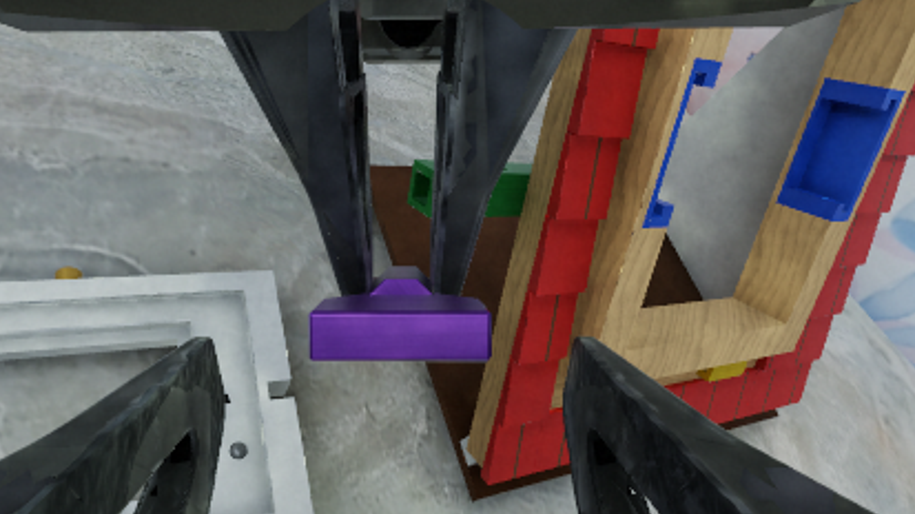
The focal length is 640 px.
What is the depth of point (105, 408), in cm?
7.4
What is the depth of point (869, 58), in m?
0.28
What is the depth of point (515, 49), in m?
0.09
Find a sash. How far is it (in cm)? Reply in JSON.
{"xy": [269, 464], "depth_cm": 23.6}
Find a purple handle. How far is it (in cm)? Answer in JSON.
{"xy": [410, 302], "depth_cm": 10.5}
